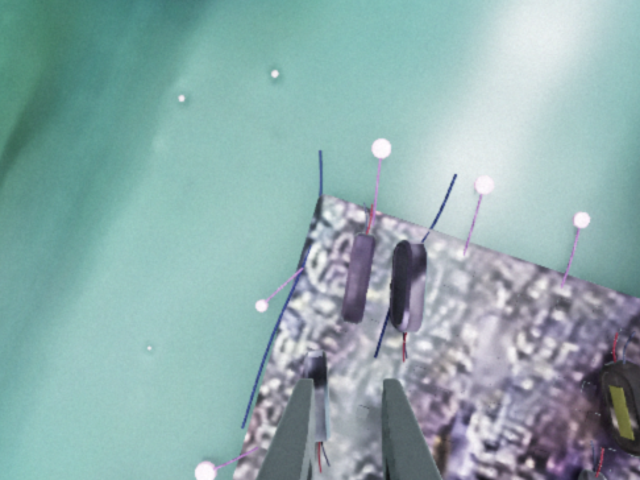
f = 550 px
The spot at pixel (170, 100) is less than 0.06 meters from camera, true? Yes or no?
no

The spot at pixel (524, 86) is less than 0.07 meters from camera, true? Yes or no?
no

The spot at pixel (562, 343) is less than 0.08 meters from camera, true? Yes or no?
no

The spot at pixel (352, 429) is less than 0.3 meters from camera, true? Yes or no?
yes

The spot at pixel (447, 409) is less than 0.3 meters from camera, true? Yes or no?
yes

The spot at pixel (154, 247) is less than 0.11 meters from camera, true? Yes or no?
no

